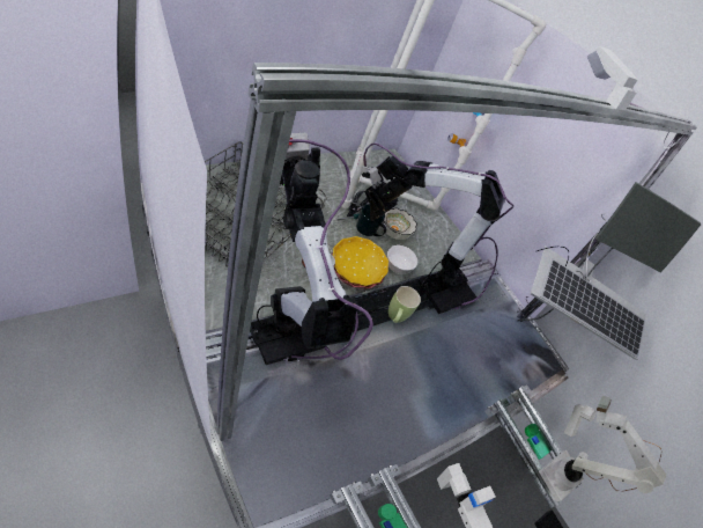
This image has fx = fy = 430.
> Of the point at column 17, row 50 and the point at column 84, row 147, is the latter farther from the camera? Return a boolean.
true
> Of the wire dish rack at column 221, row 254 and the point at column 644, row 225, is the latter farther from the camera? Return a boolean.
false
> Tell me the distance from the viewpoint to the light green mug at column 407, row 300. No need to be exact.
The z-distance from the camera to the light green mug at column 407, row 300 is 1.4 metres.
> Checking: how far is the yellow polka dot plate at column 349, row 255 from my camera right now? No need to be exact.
Relative to the camera, the yellow polka dot plate at column 349, row 255 sits at a depth of 1.4 metres.
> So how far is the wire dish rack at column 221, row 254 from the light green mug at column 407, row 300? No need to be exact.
The 3D distance between the wire dish rack at column 221, row 254 and the light green mug at column 407, row 300 comes to 0.6 metres.
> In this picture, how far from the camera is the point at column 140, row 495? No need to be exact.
The range from the camera to the point at column 140, row 495 is 1.4 metres.
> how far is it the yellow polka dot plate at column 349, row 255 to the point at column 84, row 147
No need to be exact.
The distance from the yellow polka dot plate at column 349, row 255 to the point at column 84, row 147 is 1.0 metres.
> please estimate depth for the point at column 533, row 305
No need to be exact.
In this image, the depth of the point at column 533, row 305 is roughly 1.5 metres.
